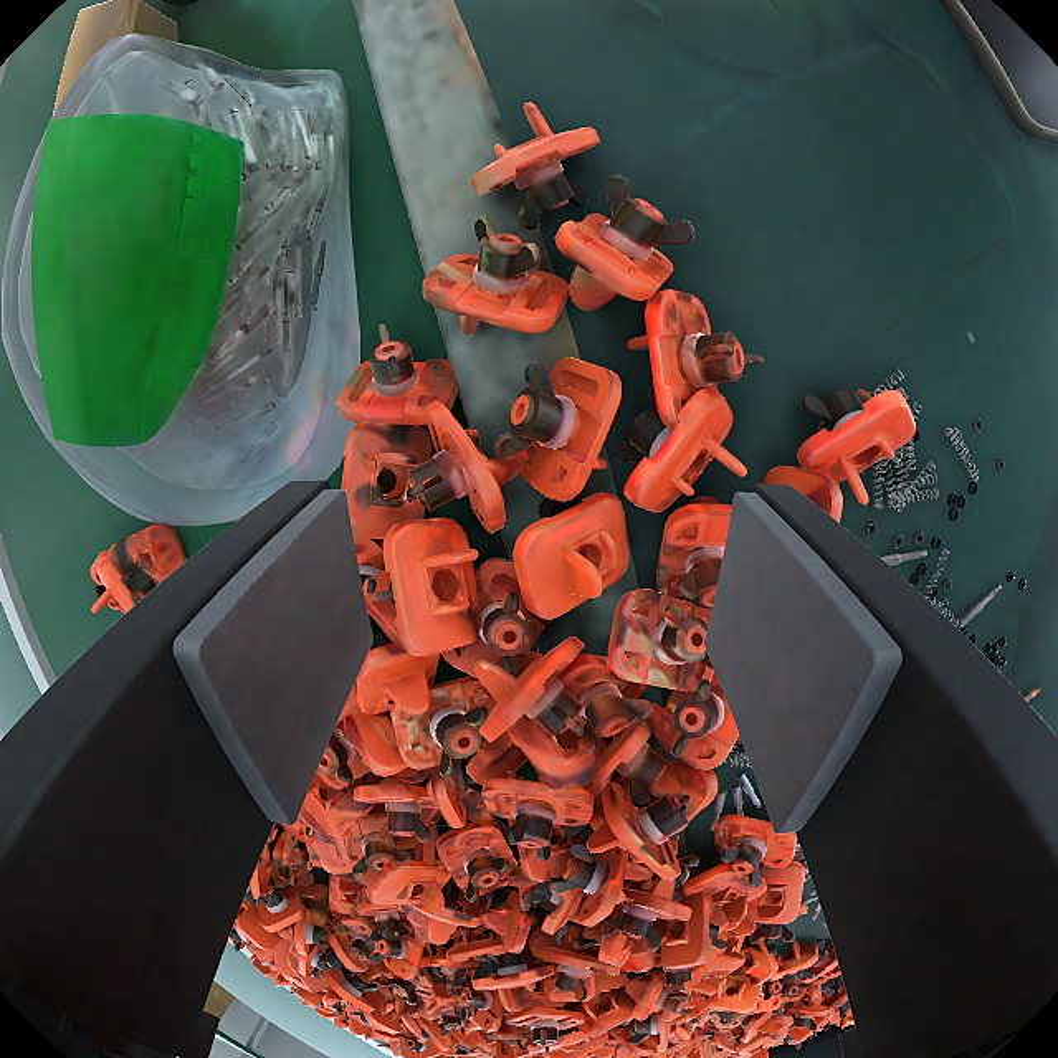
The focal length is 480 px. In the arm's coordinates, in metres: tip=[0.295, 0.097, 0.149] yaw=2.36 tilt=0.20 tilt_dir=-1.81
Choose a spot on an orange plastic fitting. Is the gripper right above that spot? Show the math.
Orange plastic fitting: at (534, 167)
Where the gripper would land: (563, 497)
Offset right in the picture ~ -0.007 m
Offset up in the picture ~ 0.087 m
Picture right, in the arm's axes = (cos(yaw), sin(yaw)) = (cos(2.36), sin(2.36)) = (-0.710, 0.704)
Picture up, in the arm's axes = (-sin(yaw), cos(yaw)) = (-0.704, -0.710)
Move = offset right * picture right + offset up * picture up = -0.007 * (-0.710, 0.704) + 0.087 * (-0.704, -0.710) = (-0.056, -0.067) m
New position = tip + move = (0.295, 0.097) + (-0.056, -0.067) = (0.239, 0.030) m
Length of the move = sqrt((-0.056)**2 + (-0.067)**2) = 0.087 m
Lined up (within 0.02 m)? 0.087 >= 0.02, so no
